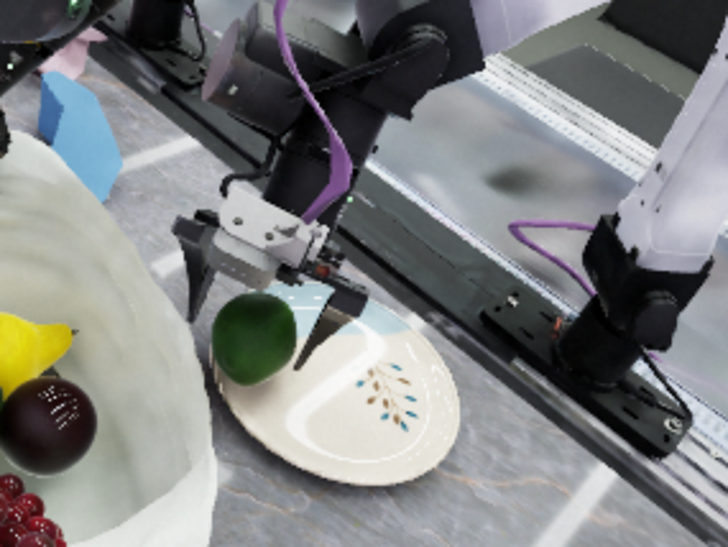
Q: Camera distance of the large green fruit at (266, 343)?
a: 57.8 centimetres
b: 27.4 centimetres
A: a
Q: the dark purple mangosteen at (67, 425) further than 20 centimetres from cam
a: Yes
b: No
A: a
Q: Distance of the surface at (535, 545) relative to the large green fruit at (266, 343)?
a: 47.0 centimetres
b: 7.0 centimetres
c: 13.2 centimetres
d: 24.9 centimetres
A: d
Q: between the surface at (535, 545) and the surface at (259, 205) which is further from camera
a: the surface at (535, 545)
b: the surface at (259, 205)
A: a
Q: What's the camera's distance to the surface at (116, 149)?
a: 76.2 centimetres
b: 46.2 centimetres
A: a
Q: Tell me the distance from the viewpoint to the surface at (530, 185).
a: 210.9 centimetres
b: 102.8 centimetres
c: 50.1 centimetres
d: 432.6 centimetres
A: b
